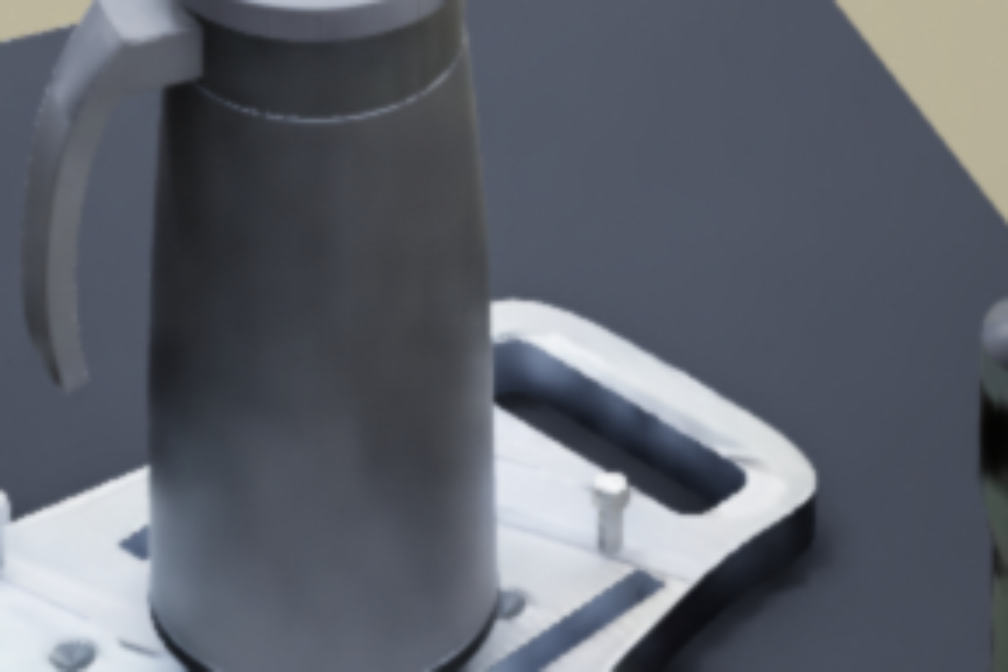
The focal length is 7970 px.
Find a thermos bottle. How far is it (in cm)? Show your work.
Position in the image: (365, 484)
Edges: (28, 333), (489, 320)
Apparent span = √((489 - 28)² + (333 - 320)²) = 461 px
Physical span ≈ 12.4 cm
Distance from the camera = focal length · physical span / apparent span = 7970 · 12.4 / 461 = 214.4 cm
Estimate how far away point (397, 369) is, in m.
2.120
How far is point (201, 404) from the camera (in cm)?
213.8
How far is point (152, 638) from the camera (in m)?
2.207
